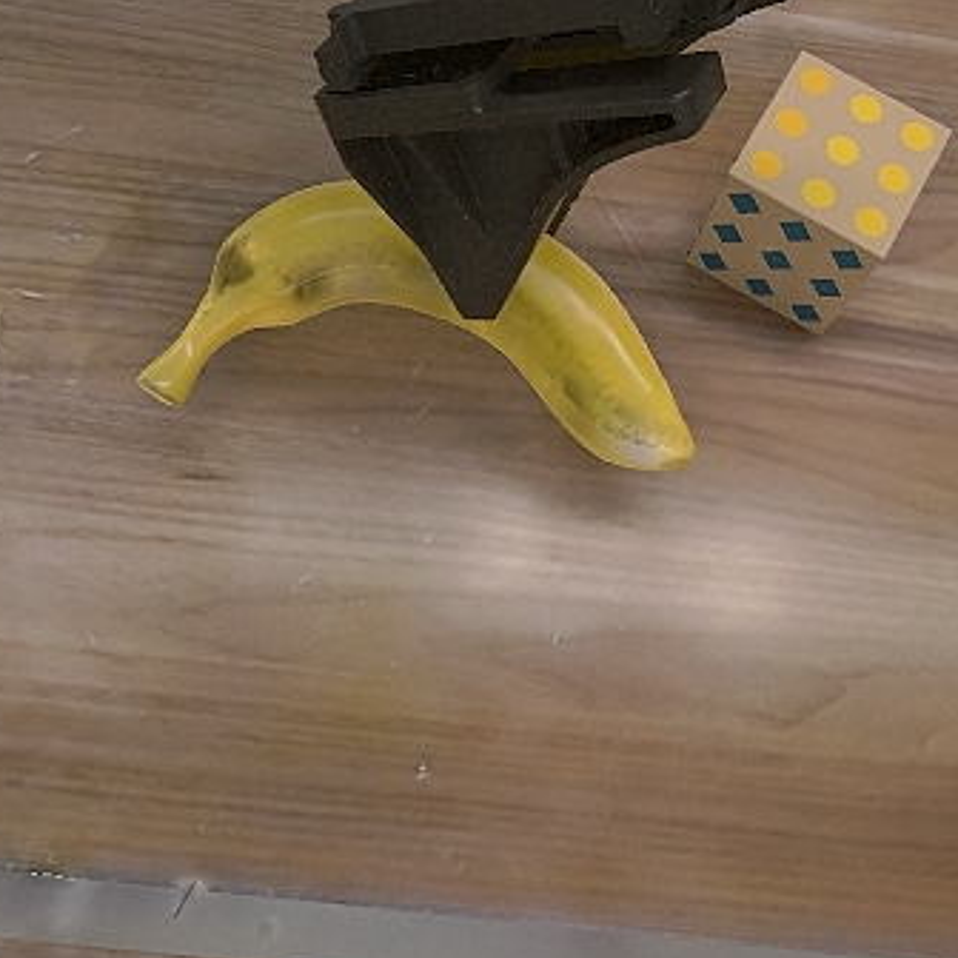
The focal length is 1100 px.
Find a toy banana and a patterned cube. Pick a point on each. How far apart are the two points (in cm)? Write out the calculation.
Toy banana: pixel (283, 272), depth ≈ 33.2 cm
Patterned cube: pixel (814, 178), depth ≈ 34.7 cm
Gap in the image plane ≈ 16.8 cm
Depth gap = 34.7 - 33.2 = 1.5 cm
Distance = sqrt(gap in the image plane^2 + depth gap^2) = sqrt(16.8^2 + 1.5^2) = 16.9 cm
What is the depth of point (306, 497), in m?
0.362
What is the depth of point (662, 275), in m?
0.397
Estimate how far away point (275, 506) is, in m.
0.360
